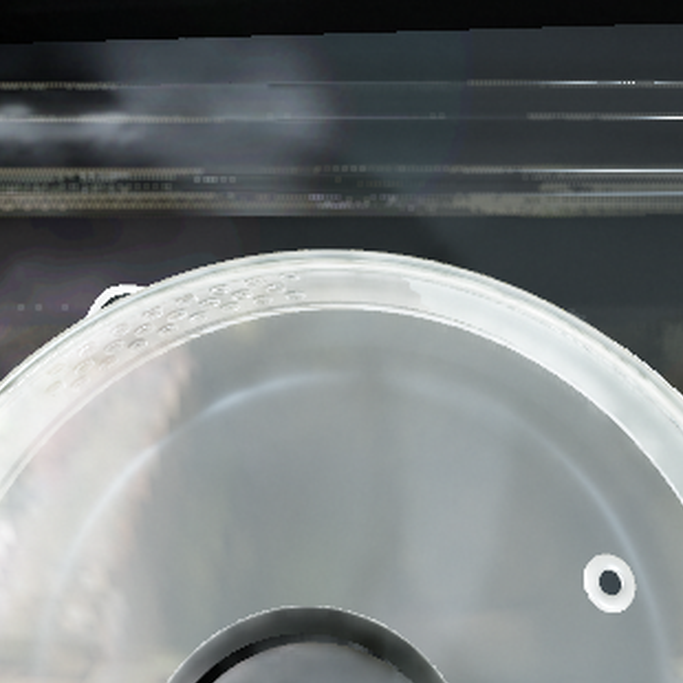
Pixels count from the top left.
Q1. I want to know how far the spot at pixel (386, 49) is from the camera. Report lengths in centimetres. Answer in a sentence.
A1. Relative to the camera, the spot at pixel (386, 49) sits at a depth of 30.9 centimetres.

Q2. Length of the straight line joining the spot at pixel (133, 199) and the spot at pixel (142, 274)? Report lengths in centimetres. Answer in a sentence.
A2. From the spot at pixel (133, 199) to the spot at pixel (142, 274) it is 3.0 centimetres.

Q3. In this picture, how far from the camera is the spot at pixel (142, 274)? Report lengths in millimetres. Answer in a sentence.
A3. From where the picture was taken, the spot at pixel (142, 274) is about 318 millimetres away.

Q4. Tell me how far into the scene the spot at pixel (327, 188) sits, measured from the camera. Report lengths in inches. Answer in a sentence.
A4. Along the camera's viewing axis, the spot at pixel (327, 188) is 12.6 inches out.

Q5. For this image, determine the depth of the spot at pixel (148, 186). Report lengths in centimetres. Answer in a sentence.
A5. The spot at pixel (148, 186) appears at a camera distance of 32.2 centimetres.

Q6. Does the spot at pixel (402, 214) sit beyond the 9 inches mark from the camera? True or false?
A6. true

